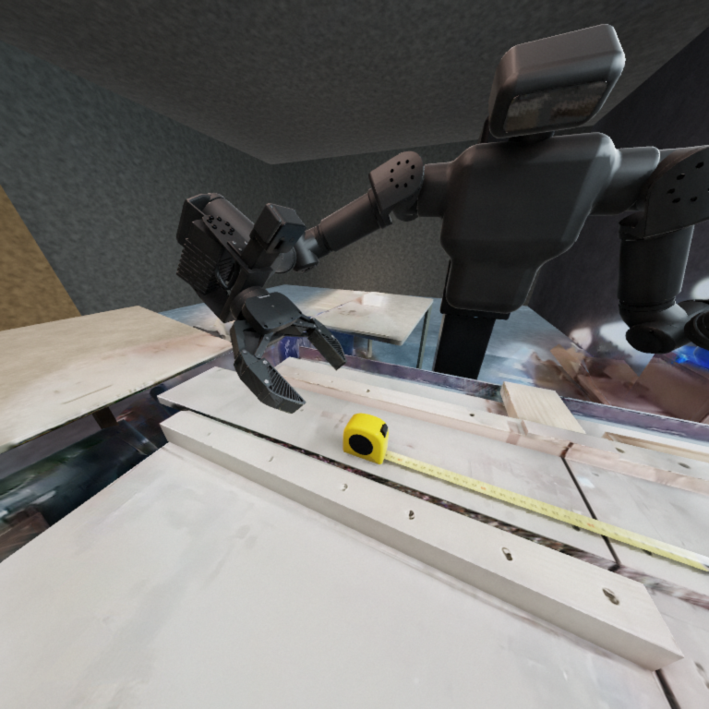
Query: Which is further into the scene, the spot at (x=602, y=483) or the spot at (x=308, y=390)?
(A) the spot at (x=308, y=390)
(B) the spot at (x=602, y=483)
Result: (A)
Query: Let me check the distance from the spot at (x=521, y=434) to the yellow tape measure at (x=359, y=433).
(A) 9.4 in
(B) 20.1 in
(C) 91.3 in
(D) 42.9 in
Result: (A)
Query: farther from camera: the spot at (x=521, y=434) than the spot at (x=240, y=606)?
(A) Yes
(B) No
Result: (A)
